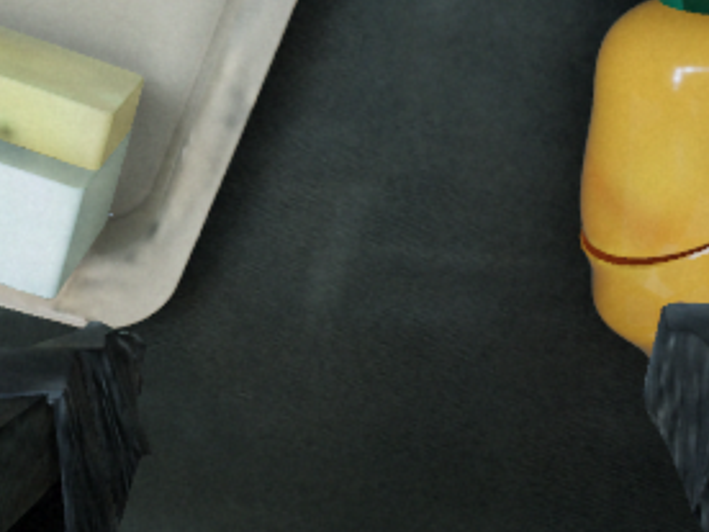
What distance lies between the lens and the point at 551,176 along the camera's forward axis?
0.689 ft

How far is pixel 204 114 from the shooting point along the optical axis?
0.641 ft

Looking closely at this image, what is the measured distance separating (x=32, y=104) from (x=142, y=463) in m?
0.097

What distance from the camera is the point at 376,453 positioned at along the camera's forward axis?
23.9 centimetres

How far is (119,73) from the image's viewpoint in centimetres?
19.4

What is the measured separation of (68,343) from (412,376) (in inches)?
4.82

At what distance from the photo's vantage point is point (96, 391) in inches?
4.46

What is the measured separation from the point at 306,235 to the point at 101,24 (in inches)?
2.22

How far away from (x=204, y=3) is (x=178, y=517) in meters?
0.117

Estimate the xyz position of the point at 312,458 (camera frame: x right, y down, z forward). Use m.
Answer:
(-0.009, 0.042, 0.240)

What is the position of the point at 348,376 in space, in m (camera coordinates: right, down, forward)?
(-0.001, 0.023, 0.231)

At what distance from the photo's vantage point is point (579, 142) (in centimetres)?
20.7

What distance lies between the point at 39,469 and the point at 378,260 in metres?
0.126

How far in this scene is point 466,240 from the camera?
217 millimetres

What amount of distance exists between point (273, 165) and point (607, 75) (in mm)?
68

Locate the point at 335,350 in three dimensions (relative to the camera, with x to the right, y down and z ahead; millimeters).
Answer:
(-4, 18, 229)

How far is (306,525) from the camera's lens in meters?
0.248

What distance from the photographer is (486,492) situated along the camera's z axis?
24.2cm
